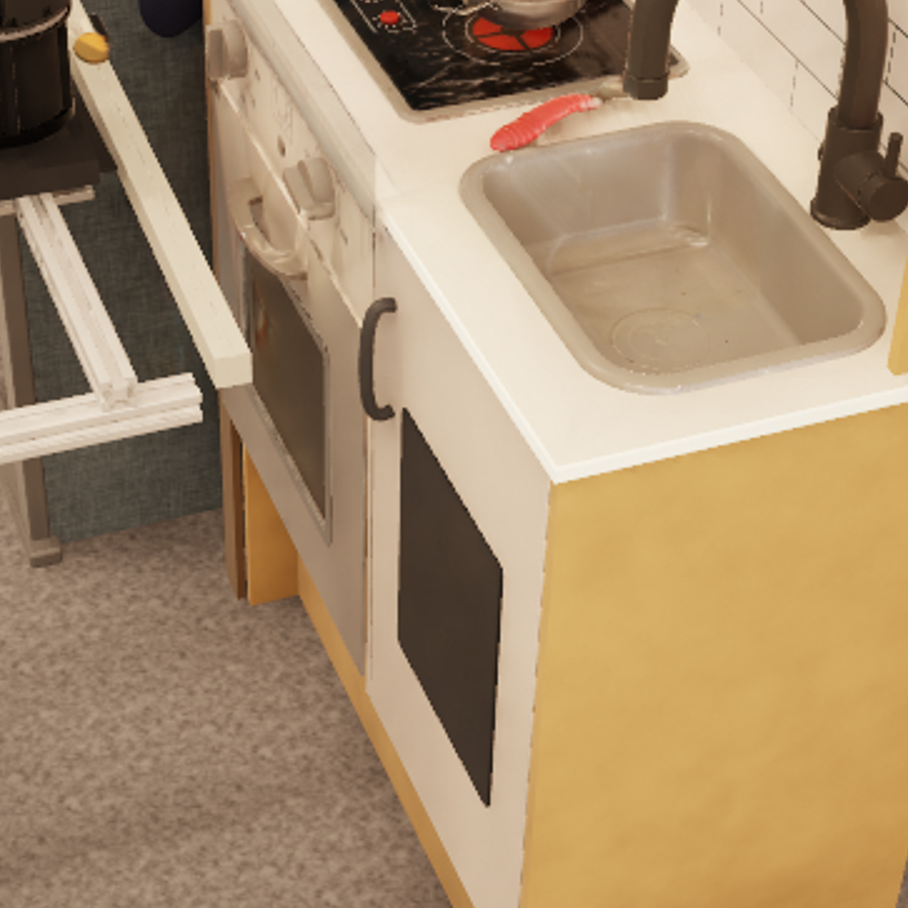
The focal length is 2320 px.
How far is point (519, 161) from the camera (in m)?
1.381
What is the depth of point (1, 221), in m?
1.830
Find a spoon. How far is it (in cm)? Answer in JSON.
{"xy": [526, 121], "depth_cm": 139.7}
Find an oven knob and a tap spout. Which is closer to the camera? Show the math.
Oven knob: at (226, 56), depth ≈ 159.0 cm
Tap spout: at (871, 56), depth ≈ 127.5 cm
Comparison: 127.5 < 159.0
Answer: tap spout
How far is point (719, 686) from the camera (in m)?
1.335
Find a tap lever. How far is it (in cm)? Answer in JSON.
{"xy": [896, 196], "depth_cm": 129.5}
